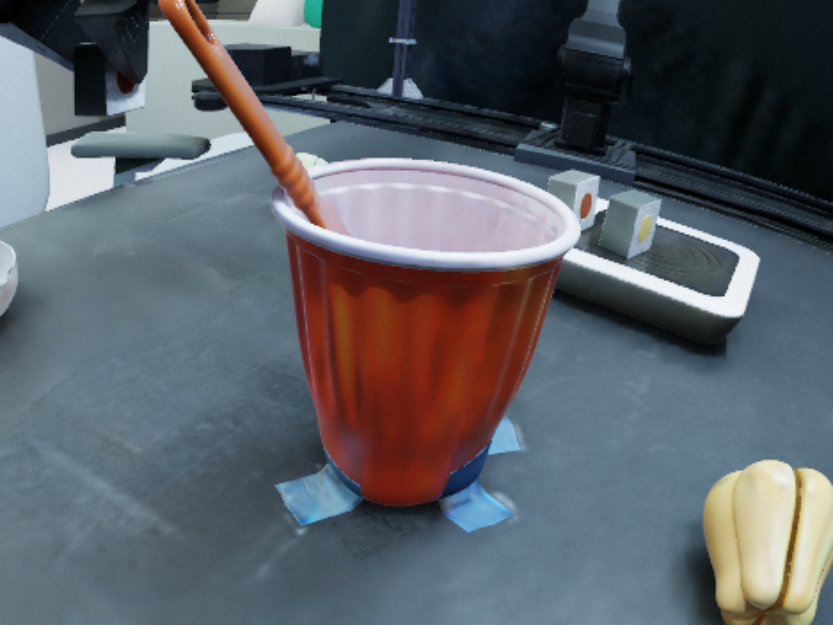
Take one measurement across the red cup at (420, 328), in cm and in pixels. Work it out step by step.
Physical size ≈ 13.1 cm
Opposite edges: (413, 505), (427, 161)
Size in the image = √((427 - 413)² + (505 - 161)²) = 344 px
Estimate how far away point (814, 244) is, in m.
0.608
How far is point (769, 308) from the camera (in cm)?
43.5
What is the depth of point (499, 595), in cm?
20.6
